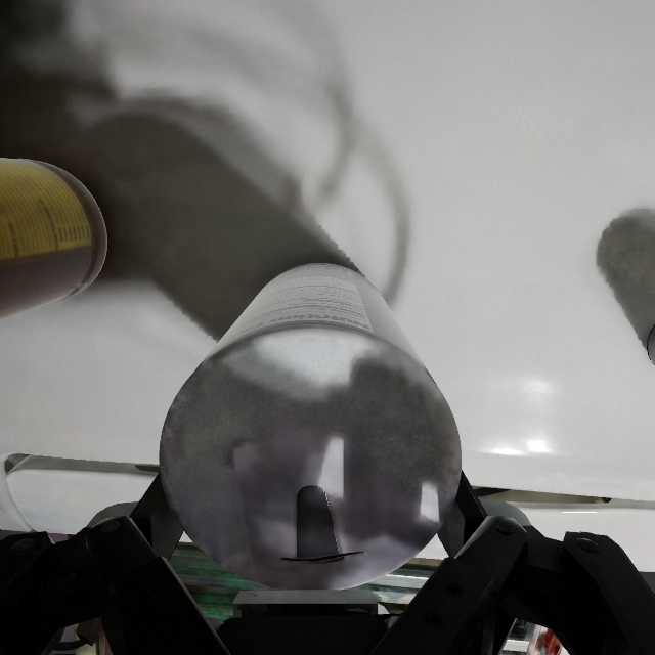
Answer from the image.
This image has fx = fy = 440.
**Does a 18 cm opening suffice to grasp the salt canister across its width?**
Yes.

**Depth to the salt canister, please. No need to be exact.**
12 cm.

